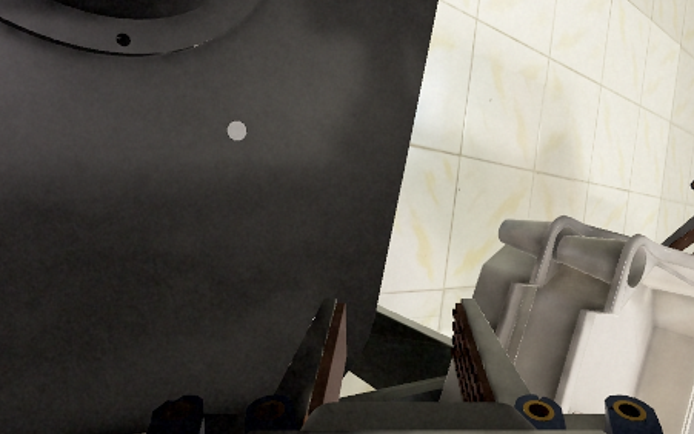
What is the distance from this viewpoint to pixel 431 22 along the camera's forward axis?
364 millimetres

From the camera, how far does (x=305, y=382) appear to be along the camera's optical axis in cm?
11.1

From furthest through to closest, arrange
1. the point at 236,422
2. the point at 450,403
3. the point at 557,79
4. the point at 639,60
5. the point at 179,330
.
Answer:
the point at 639,60
the point at 557,79
the point at 179,330
the point at 236,422
the point at 450,403

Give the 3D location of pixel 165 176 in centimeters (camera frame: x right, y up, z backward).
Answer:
(-10.3, 2.4, -26.8)

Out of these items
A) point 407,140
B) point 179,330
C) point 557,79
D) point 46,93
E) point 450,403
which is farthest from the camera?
point 557,79

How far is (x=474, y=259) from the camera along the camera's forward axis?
1037mm

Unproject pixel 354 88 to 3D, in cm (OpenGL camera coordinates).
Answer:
(0.7, 9.7, -33.1)

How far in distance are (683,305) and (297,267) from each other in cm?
38.6

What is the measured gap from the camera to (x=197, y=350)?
0.969 feet

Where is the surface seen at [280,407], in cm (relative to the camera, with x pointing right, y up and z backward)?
(-1.3, -3.9, -9.6)

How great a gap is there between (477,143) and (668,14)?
1171 millimetres

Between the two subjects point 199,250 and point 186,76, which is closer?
point 186,76

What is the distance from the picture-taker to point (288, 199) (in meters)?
0.314

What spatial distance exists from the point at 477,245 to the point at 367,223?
74.4cm

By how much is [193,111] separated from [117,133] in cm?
4.1

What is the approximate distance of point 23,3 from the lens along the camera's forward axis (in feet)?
0.696

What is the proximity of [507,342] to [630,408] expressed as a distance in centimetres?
23.7

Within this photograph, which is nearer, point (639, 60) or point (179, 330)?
point (179, 330)

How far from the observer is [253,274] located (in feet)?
1.012

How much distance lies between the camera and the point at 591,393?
15.77 inches

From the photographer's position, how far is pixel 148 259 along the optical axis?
0.888ft

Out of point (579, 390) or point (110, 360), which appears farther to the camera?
point (579, 390)

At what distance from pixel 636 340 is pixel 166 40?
0.493 metres
